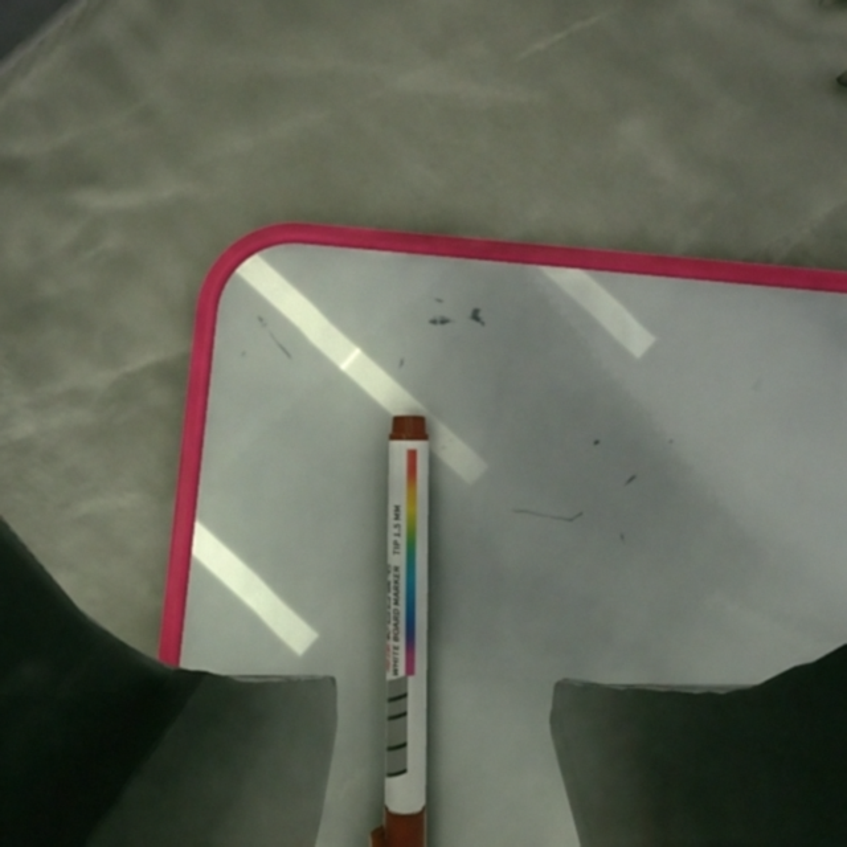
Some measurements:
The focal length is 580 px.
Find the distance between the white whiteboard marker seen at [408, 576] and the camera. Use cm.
14.5
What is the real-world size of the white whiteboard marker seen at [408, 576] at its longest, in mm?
99
